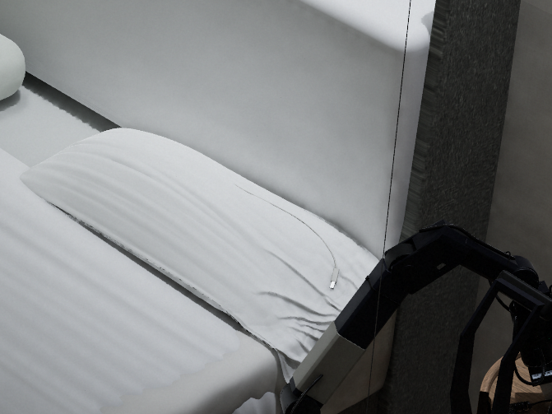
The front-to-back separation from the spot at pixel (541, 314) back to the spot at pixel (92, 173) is 2.8 ft.
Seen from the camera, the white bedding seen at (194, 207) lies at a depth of 14.8 ft.
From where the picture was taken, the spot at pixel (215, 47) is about 15.1 ft away.
